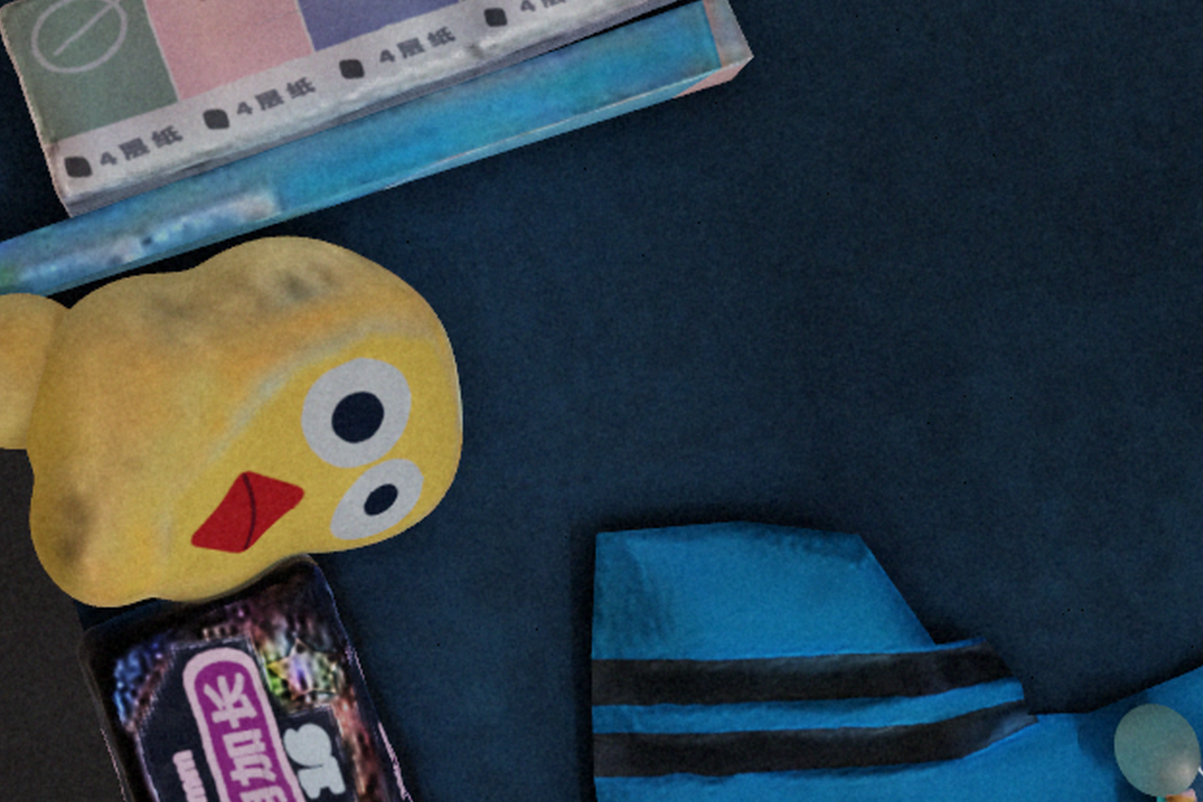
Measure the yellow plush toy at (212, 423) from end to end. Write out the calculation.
True size ~ 15.2 cm
Edge pixels: (31, 464), (456, 370)
Size in pixels = sqrt((456 - 31)**2 + (464 - 370)**2) = 435 px
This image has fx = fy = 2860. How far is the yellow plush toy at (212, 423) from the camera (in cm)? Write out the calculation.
Depth = focal length * true size / size in pixels = 2860 * 15.2 / 435 = 99.9 cm
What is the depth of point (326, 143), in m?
1.040
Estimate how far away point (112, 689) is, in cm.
101.3
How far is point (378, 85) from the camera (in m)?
1.035
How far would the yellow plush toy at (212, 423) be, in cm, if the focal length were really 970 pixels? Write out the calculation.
Depth = focal length * true size / size in pixels = 970 * 15.2 / 435 = 33.9 cm
